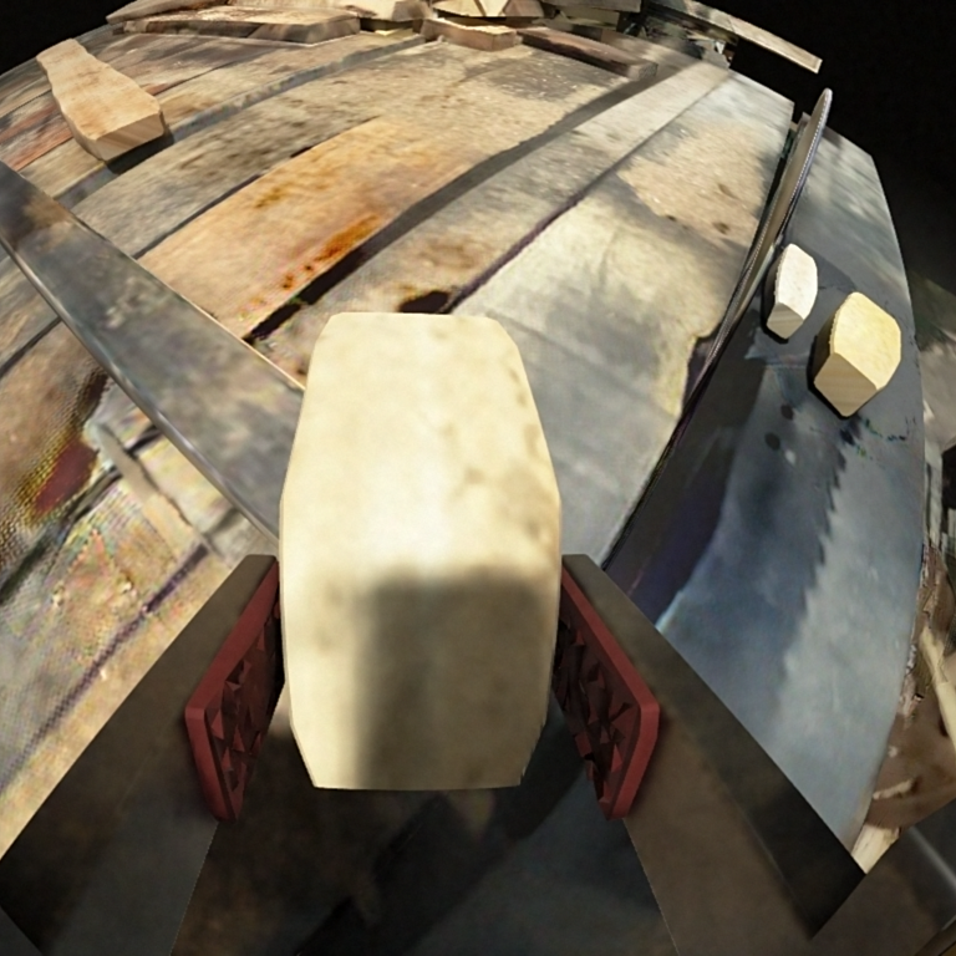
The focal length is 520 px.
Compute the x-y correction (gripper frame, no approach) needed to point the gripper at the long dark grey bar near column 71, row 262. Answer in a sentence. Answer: The in-plane displacement from the gripper axis to the long dark grey bar near column 71, row 262 amounts to 0.15 m to the left and 0.09 m up.
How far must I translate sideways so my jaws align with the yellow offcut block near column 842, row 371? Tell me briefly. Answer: About 0.18 m to the right, I think.
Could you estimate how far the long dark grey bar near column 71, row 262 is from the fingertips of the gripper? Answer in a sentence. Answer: That's about 0.21 m.
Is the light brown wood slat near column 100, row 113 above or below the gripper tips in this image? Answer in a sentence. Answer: The light brown wood slat near column 100, row 113 appears above the gripper tips in the image.
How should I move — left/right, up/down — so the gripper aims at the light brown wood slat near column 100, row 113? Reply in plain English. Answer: 0.22 m to the left and 0.24 m up, then it's aligned.
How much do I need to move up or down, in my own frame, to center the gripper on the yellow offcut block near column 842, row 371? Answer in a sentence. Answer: I'd say 0.05 m up.
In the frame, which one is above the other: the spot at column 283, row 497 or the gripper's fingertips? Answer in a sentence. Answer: The spot at column 283, row 497 appears above the gripper's fingertips in the frame.
